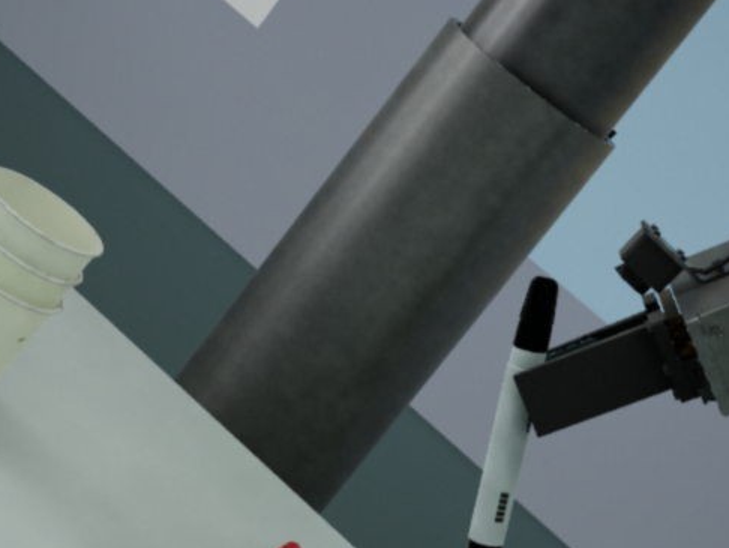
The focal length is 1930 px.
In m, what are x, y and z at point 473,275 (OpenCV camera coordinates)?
(0.080, 0.001, 1.418)

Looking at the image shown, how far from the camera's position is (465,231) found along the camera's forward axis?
55.07 inches

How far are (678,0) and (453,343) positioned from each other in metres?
0.302

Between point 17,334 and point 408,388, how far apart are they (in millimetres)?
505

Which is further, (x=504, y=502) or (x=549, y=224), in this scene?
(x=549, y=224)

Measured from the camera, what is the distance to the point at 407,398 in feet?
4.821

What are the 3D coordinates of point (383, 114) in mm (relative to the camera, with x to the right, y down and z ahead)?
(14, -118, 1437)

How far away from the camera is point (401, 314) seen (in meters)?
1.414

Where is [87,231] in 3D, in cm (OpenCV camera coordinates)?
(-14.9, -2.3, 104.0)

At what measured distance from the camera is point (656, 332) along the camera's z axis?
83.3 cm

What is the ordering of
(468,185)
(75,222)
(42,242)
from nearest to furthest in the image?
(42,242) → (75,222) → (468,185)

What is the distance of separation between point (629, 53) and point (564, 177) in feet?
0.328

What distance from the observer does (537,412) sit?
866 millimetres

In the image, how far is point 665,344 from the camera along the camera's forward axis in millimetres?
833

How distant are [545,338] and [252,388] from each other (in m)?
0.591

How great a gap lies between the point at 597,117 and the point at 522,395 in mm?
571

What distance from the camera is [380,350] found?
1422 millimetres

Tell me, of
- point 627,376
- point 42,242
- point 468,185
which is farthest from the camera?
point 468,185

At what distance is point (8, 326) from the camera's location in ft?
3.271

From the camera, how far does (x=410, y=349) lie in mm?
1430

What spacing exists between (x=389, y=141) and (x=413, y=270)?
9.6 centimetres

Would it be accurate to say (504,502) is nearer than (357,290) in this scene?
Yes

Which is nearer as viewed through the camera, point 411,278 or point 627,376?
point 627,376
